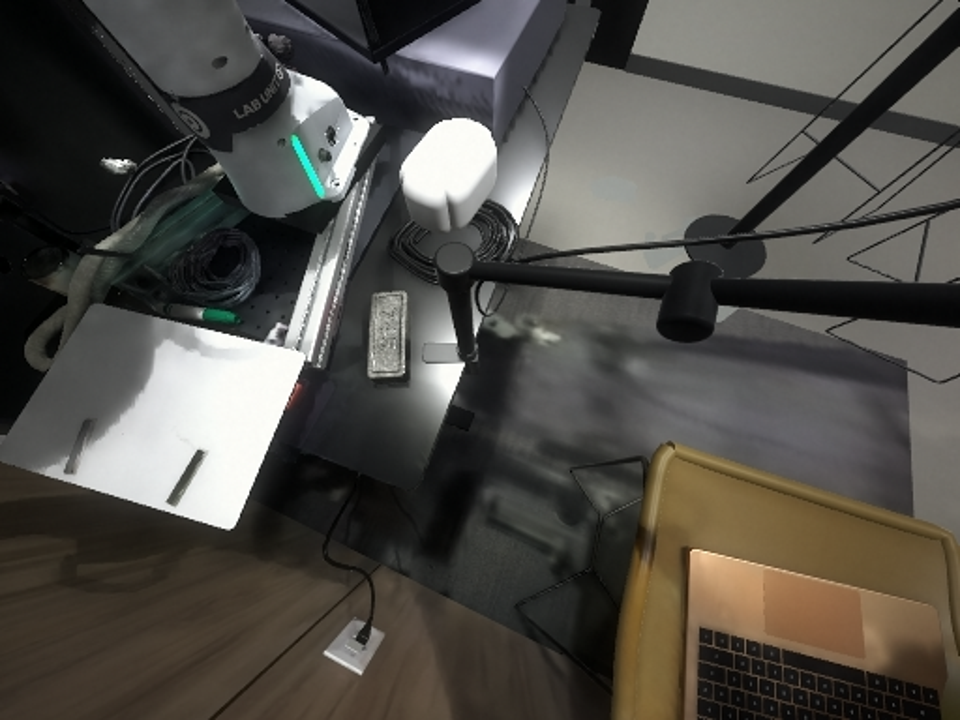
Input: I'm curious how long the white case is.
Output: 16.0 cm
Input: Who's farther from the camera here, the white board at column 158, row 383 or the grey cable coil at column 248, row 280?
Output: the grey cable coil
